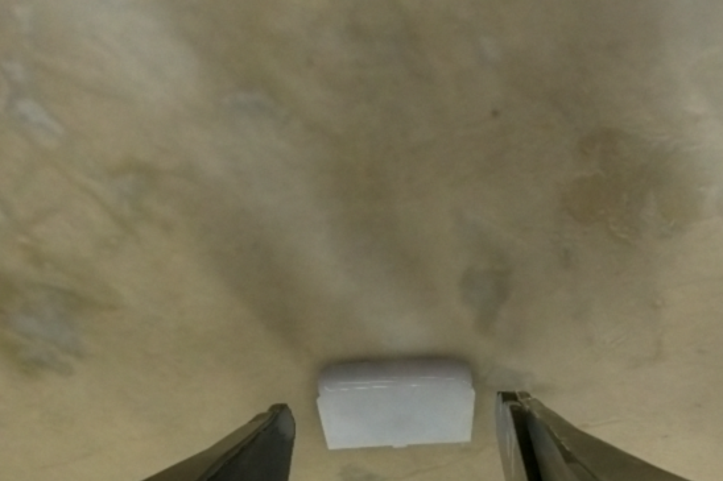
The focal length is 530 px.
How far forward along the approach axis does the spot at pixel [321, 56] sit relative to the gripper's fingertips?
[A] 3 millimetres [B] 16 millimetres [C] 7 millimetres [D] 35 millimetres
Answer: [D]
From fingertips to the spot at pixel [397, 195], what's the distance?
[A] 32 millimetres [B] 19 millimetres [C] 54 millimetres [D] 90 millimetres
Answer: [C]
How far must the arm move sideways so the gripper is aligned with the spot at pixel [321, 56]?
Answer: left 12 millimetres
